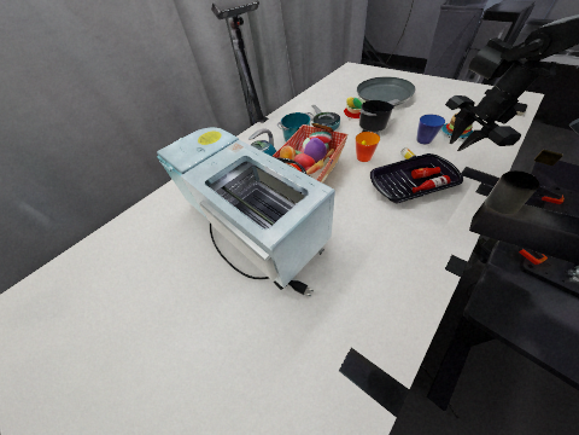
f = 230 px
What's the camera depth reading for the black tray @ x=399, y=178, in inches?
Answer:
28.7 inches
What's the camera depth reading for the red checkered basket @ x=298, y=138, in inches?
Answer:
31.4 inches
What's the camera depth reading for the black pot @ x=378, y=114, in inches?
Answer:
32.4 inches
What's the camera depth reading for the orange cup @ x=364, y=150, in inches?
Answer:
29.3 inches
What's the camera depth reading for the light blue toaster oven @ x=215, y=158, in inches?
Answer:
21.9 inches
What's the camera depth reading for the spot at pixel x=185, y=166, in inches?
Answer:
21.2 inches
